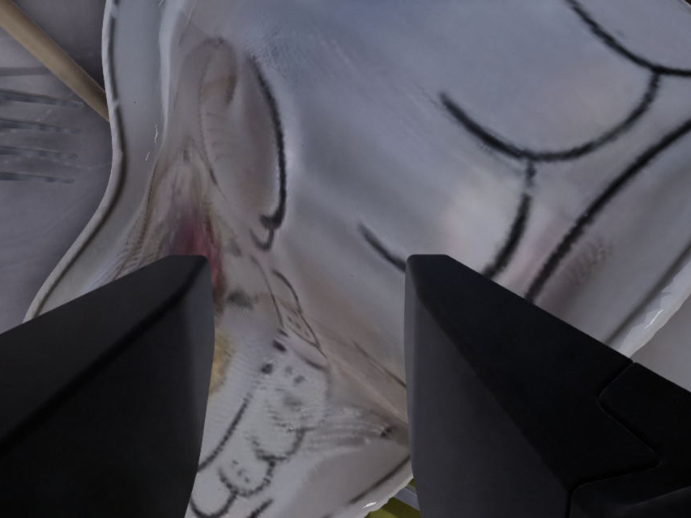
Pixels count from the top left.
Tell me the distance from the viewpoint to the spot at pixel <331, 59>. ~15.8 cm
If I'm looking through this camera, how far away is the spot at pixel <366, 106>? ~15.2 cm
Which one is farther, camera-wise: the spot at pixel <303, 3> or the spot at pixel <688, 448>? The spot at pixel <303, 3>
What's the z-distance of the spot at pixel <398, 367> from the camera? ~15.6 cm
How far back from the lens is the spot at pixel <330, 444>? ~19.1 cm
camera to the spot at pixel <482, 430> distance pls ~6.1 cm
If you measured straight from the spot at pixel <398, 367> to the spot at pixel <366, 106> with a ruler, what would you get? ~4.2 cm
